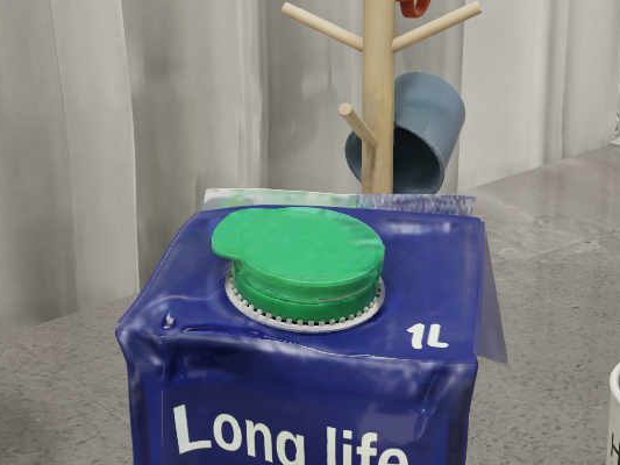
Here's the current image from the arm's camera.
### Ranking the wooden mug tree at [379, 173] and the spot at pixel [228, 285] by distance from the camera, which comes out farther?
the wooden mug tree at [379, 173]

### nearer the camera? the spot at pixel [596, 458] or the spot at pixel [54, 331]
the spot at pixel [596, 458]

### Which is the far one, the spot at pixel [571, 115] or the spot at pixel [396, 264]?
the spot at pixel [571, 115]

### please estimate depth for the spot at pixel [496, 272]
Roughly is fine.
73 centimetres

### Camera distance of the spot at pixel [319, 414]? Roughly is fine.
17 centimetres

